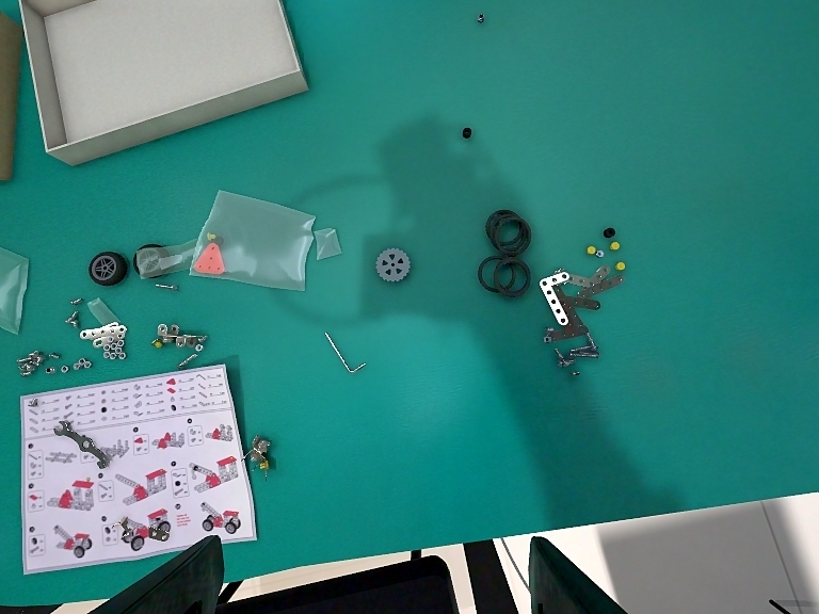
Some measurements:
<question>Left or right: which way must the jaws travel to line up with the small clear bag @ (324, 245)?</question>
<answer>left</answer>
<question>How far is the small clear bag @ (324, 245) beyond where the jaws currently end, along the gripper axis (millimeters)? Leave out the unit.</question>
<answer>251</answer>
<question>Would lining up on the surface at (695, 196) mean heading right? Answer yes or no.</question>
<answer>yes</answer>
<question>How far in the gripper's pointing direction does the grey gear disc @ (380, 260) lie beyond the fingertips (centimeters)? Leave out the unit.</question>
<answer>24.3</answer>
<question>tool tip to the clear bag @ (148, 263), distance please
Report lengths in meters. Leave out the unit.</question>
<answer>0.361</answer>
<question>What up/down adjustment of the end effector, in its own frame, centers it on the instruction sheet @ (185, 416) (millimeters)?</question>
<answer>down: 78</answer>
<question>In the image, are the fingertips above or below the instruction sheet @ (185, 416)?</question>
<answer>below</answer>
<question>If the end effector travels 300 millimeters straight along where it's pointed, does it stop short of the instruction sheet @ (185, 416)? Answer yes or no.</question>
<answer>no</answer>
